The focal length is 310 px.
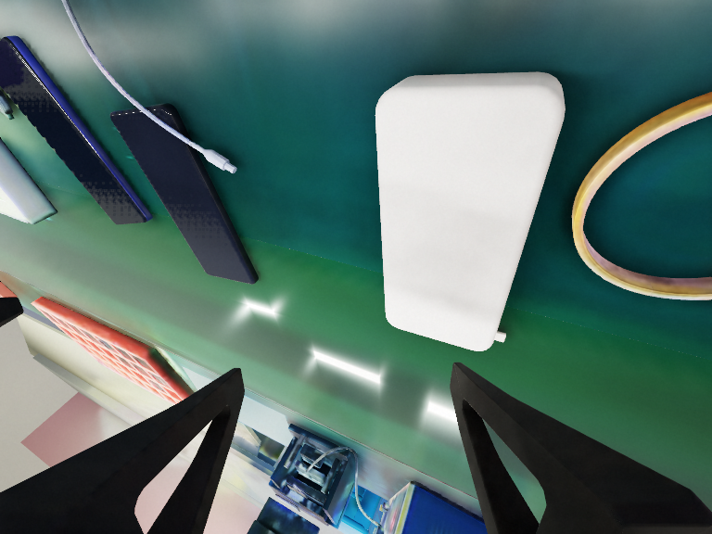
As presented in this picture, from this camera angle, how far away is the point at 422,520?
457mm

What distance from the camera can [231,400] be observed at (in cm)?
12.0

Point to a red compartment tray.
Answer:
[167,370]

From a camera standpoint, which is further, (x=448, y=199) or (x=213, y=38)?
(x=213, y=38)

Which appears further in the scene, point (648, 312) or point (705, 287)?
point (648, 312)

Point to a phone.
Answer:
(207,213)

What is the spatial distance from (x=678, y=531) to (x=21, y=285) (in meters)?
1.33

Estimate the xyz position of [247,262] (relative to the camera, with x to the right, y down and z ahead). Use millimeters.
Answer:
(-102, -4, 289)

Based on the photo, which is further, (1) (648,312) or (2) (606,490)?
(1) (648,312)

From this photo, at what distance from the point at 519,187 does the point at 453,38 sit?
6.7 cm

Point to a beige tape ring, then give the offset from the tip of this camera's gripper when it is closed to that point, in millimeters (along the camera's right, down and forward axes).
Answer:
(642,283), offset (140, -39, 15)

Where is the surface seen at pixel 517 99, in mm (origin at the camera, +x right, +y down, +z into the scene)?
(55, -57, 105)

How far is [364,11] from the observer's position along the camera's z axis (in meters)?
0.13

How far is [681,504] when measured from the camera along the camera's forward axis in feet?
0.18

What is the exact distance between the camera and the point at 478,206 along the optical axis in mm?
135

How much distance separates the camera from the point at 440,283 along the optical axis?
17.2cm

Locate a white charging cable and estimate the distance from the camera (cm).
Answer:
[231, 168], 21.4 cm

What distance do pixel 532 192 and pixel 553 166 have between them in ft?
0.10

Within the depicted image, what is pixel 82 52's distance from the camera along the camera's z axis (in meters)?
0.22

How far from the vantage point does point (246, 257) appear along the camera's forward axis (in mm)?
287

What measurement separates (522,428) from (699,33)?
136mm

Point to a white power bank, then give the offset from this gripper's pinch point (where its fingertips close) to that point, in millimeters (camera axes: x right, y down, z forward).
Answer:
[435,242], offset (44, -59, 25)
